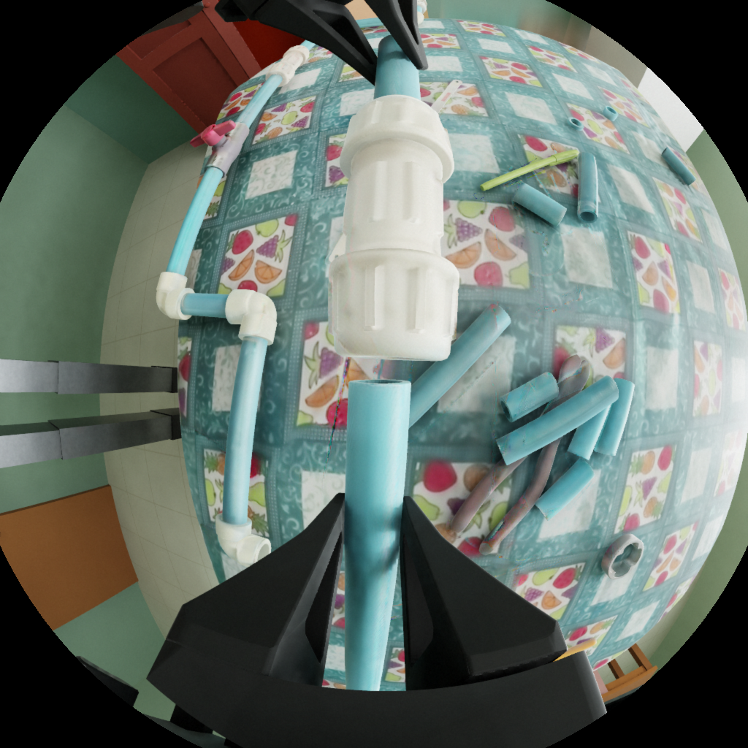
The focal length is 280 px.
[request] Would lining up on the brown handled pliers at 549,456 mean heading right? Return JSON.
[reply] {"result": true}
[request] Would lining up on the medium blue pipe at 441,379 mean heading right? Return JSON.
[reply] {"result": true}
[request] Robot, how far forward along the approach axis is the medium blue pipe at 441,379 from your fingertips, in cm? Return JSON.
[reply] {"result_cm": 10.2}
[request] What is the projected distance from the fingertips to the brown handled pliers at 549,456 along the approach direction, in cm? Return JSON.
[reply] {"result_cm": 8.1}
